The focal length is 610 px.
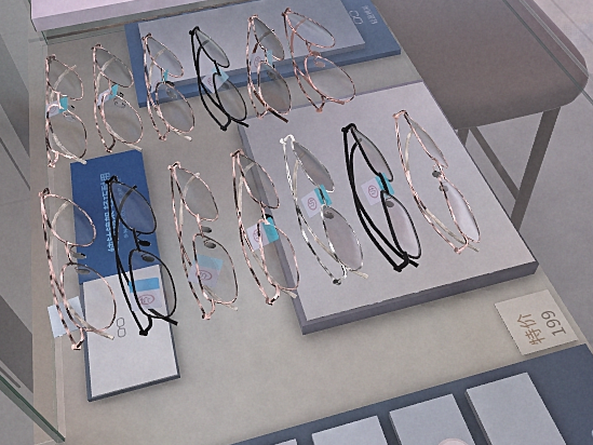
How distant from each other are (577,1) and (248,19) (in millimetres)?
1974

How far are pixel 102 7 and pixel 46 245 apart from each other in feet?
0.894

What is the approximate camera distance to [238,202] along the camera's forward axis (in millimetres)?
439

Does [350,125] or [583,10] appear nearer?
[350,125]

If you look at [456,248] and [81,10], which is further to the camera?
[81,10]

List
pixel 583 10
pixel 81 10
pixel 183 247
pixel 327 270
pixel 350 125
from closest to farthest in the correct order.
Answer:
1. pixel 327 270
2. pixel 183 247
3. pixel 350 125
4. pixel 81 10
5. pixel 583 10

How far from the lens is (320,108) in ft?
1.583

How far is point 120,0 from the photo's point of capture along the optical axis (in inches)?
22.89

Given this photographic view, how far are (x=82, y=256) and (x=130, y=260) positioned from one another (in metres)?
0.048

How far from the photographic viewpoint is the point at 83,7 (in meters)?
0.577

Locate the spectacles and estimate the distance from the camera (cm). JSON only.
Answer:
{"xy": [209, 267], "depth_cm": 38.6}

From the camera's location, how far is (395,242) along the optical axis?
38.8 centimetres

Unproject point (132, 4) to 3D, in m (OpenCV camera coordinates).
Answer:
(-0.158, -0.209, 0.584)

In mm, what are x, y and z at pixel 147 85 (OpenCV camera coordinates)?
(-128, -117, 520)

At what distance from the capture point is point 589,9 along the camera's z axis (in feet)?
6.915

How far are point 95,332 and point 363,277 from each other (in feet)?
0.566

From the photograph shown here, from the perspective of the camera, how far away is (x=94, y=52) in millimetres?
511

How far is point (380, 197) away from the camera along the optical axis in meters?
0.408
